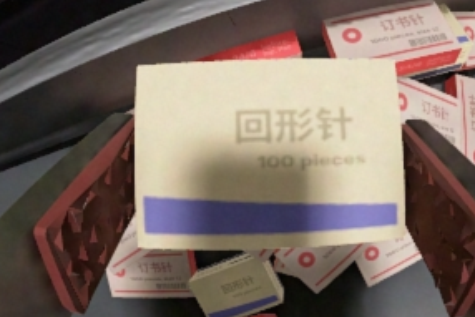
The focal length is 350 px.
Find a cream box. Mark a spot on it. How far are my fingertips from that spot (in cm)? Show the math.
Where the fingertips would meet: pixel (268, 155), depth ≈ 7.5 cm
Cream box: pixel (195, 145), depth ≈ 6.4 cm
Forward = object depth - fingertip depth = 6.4 - 7.5 = -1.1 cm
Right of the fingertips ≈ -1.4 cm
Down from the fingertips ≈ -0.3 cm
Total distance = sqrt(forward^2 + right^2 + down^2) = sqrt((-1.1)^2 + (-1.4)^2 + (-0.3)^2) = 1.8 cm
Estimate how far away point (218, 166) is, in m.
0.06
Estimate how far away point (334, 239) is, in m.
0.06
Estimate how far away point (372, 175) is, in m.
0.06
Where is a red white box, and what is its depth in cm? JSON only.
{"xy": [382, 30], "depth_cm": 17.3}
